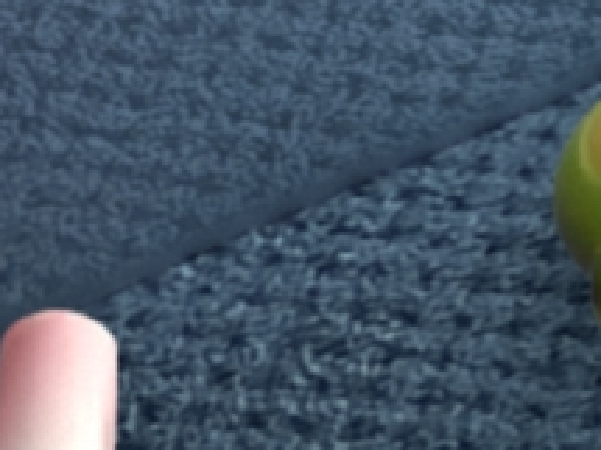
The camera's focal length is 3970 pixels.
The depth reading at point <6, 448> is 49.6 cm.
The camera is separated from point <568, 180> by 51.8 cm.
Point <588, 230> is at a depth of 51.3 cm.
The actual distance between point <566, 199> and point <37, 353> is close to 7.2 cm.
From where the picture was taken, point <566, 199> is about 51.7 cm away.
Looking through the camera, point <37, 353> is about 50.6 cm away.
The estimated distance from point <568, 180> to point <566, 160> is 0.4 cm.
